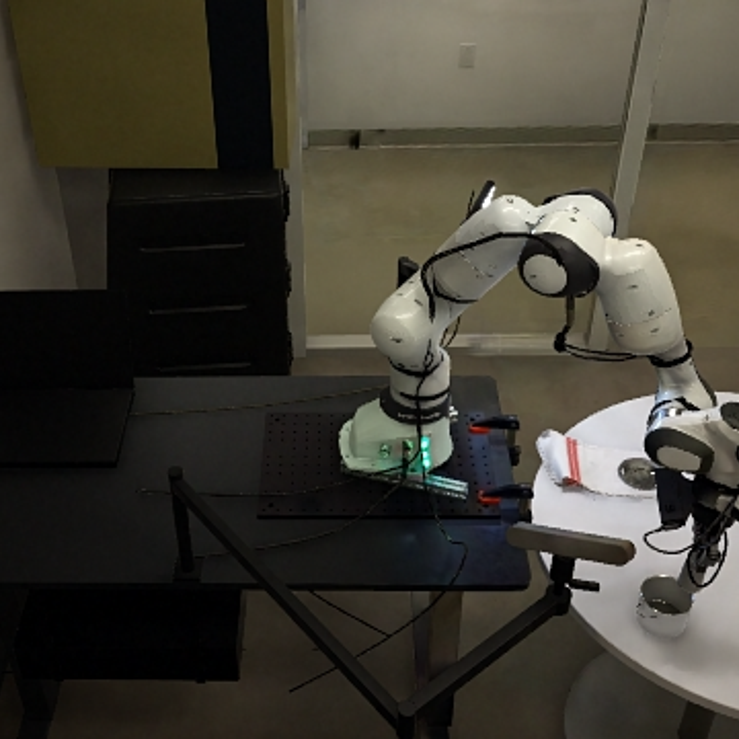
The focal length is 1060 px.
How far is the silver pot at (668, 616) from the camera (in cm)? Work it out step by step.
Actual span ~ 11.2 cm
Edge pixels: (652, 634), (673, 578)
Span in the image = sqrt((673 - 652)**2 + (634 - 578)**2) = 60 px
Depth = focal length * actual span / span in the image = 1060 * 11.2 / 60 = 197.9 cm
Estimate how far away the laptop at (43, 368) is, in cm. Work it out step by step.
Actual span ~ 38.4 cm
Edge pixels: (43, 289), (43, 467)
Span in the image = 467 - 289 = 178 px
Depth = focal length * actual span / span in the image = 1060 * 38.4 / 178 = 228.7 cm
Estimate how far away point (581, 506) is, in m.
2.225
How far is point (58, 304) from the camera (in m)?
2.272
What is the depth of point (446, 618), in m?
2.334
